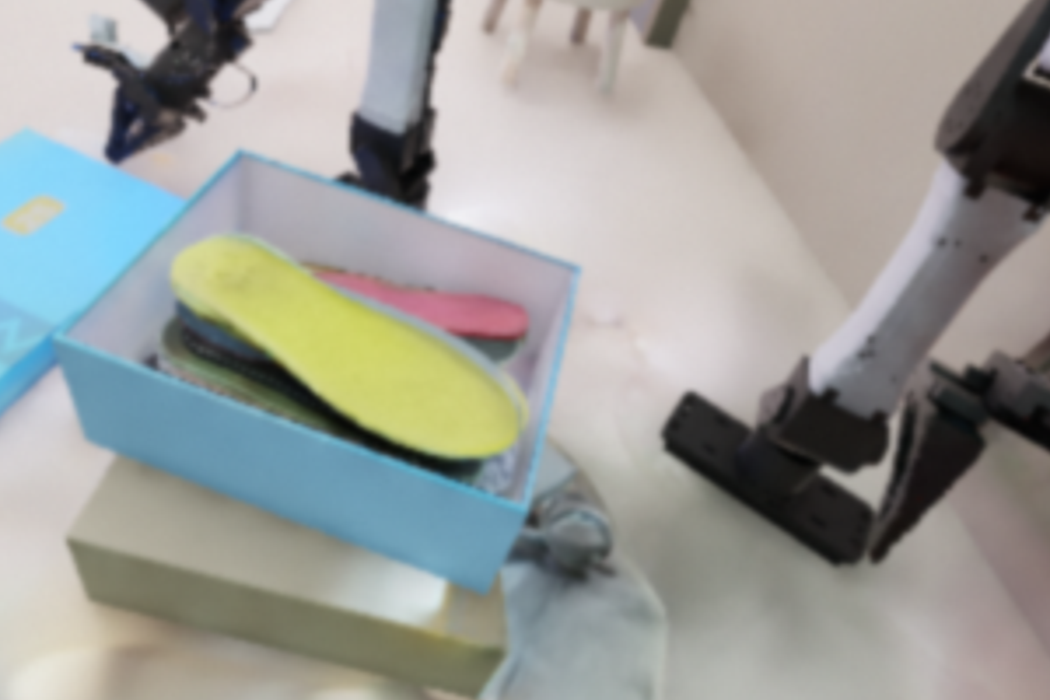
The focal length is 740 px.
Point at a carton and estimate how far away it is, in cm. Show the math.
Pixel: (383, 614)
Endpoints: (73, 518), (510, 653)
Apparent size = √((510 - 73)² + (653 - 518)²) = 457 px
True size ≈ 28.5 cm
Depth = focal length × true size / apparent size = 740 × 28.5 / 457 = 46.1 cm
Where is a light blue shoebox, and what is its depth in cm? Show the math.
Pixel: (194, 442)
Endpoints: (119, 271), (545, 436)
Apparent size = √((545 - 119)² + (436 - 271)²) = 457 px
True size ≈ 30.0 cm
Depth = focal length × true size / apparent size = 740 × 30.0 / 457 = 48.6 cm
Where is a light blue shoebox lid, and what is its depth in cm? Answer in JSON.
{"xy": [8, 236], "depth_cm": 69.8}
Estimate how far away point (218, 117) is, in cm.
94.8
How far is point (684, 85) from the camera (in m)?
1.298
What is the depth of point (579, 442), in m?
0.703
